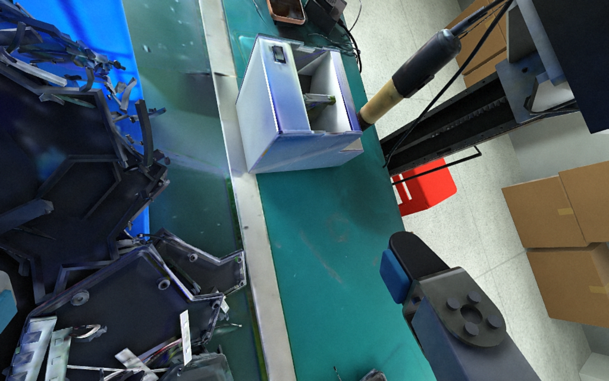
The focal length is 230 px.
[INFO] straight-line distance the dark flat panel located at x=103, y=303 to point x=101, y=79: 20.8cm
[INFO] straight-line distance the pale stepped machine located at x=285, y=90 to point x=126, y=126: 22.2cm
[INFO] straight-line distance point x=105, y=342 to point x=66, y=311: 4.4cm
[INFO] straight-line distance point x=38, y=290 to point x=292, y=16: 54.3cm
[INFO] distance from camera to the dark flat panel located at x=103, y=303: 18.5cm
